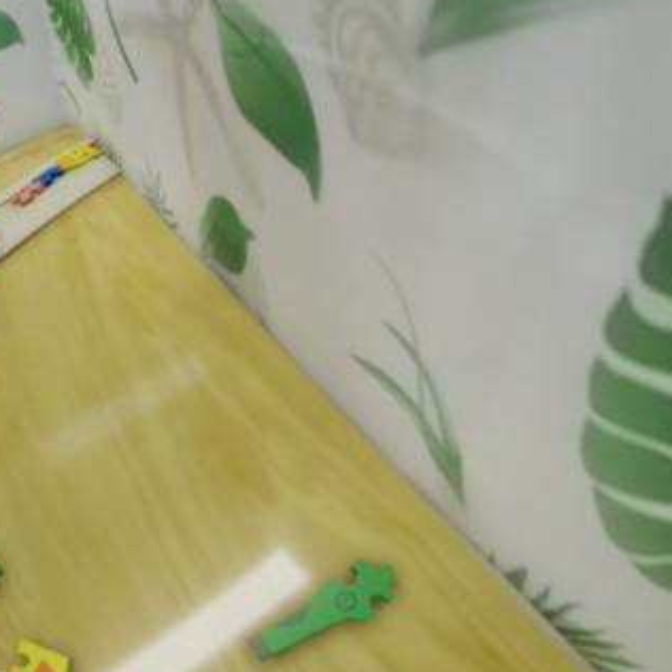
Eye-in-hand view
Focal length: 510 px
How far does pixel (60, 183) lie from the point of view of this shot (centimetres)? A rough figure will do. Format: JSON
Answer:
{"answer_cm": 51}
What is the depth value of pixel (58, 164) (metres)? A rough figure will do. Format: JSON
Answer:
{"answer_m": 0.54}
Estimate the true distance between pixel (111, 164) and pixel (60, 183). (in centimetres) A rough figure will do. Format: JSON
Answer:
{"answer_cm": 6}
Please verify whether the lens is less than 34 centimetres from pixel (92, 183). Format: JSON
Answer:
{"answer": false}
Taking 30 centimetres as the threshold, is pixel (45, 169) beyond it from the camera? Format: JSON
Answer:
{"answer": true}
